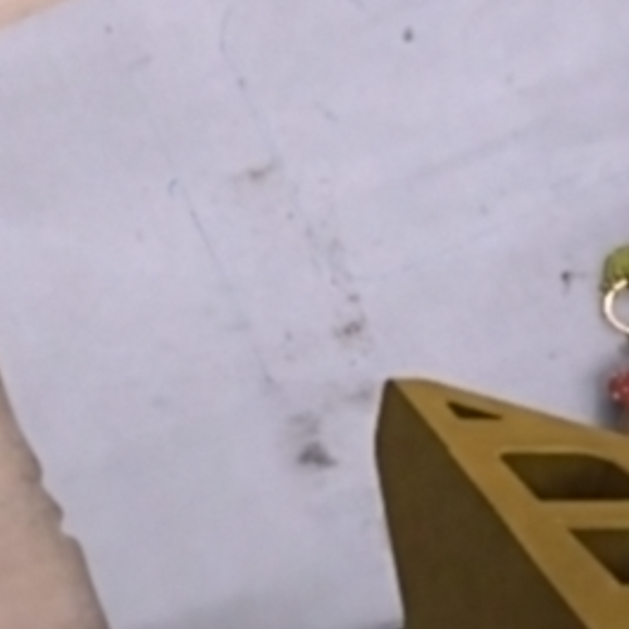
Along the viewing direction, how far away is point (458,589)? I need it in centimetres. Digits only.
7.7
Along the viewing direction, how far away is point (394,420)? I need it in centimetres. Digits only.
9.5
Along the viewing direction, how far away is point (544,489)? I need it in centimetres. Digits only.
8.3
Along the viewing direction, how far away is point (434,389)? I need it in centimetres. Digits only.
9.2
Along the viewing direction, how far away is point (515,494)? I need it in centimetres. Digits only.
7.0
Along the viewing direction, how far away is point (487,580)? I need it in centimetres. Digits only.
7.0
